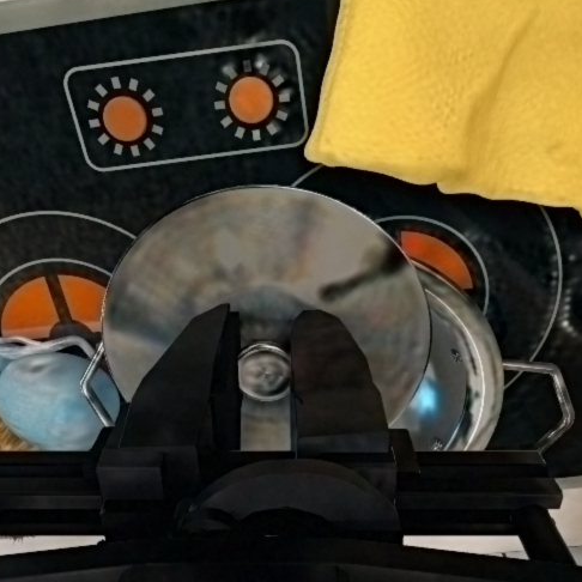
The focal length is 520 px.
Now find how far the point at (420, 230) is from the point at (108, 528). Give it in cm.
12.5
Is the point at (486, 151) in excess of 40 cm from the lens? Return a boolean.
false
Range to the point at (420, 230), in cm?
16.7
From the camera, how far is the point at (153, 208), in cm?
16.6
